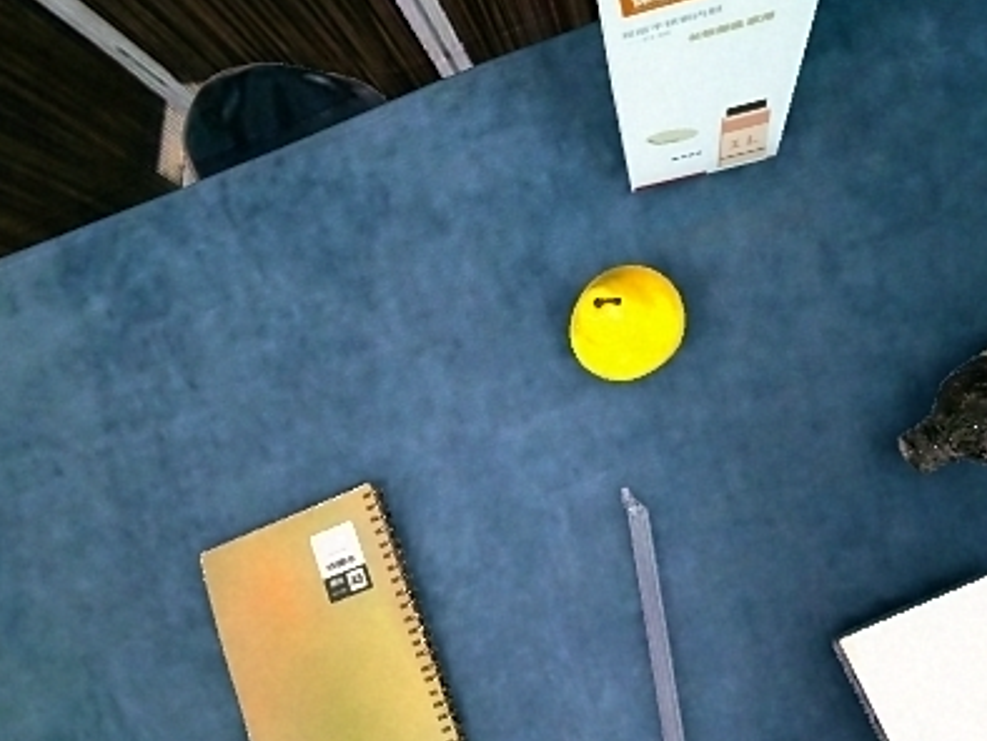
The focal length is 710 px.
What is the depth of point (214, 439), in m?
0.549
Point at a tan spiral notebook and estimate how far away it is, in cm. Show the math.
Pixel: (301, 584)
Edges: (235, 692), (430, 627)
Size in pixels = √((430 − 235)² + (692 − 627)²) = 206 px
Real size ≈ 15.3 cm
Distance from the camera = focal length × real size / size in pixels = 710 × 15.3 / 206 = 52.7 cm
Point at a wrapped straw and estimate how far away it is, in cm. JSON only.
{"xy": [662, 654], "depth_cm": 46.0}
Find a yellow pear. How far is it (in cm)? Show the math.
Pixel: (625, 311)
Edges: (584, 365), (668, 280)
Size in pixels = √((668 − 584)² + (365 − 280)²) = 120 px
Real size ≈ 7.5 cm
Distance from the camera = focal length × real size / size in pixels = 710 × 7.5 / 120 = 44.4 cm
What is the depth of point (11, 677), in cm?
56.1
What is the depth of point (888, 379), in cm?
46.3
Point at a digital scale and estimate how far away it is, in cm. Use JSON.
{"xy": [955, 667], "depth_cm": 42.3}
